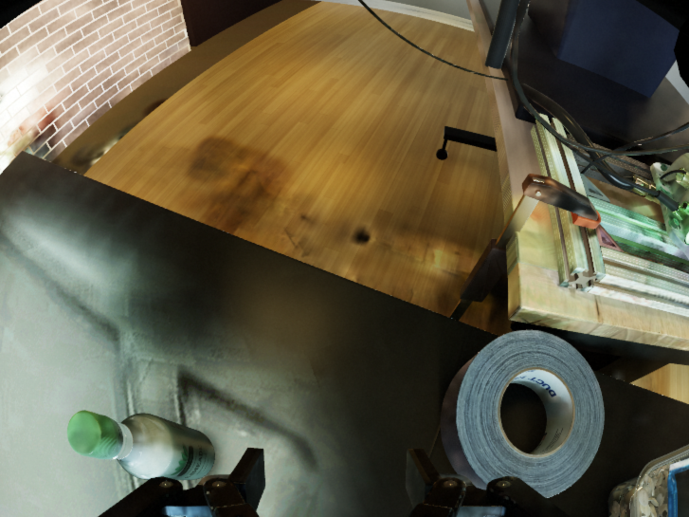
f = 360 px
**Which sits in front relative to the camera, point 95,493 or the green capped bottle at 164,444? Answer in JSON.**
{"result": "green capped bottle at 164,444"}

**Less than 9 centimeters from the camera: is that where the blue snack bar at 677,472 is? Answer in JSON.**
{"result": false}

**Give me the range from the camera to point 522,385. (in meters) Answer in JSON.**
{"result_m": 0.315}

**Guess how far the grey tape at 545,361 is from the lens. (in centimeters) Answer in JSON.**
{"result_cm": 28.0}

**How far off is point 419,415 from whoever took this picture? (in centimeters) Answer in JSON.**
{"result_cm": 30.1}

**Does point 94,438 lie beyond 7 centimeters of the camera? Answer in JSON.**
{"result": true}

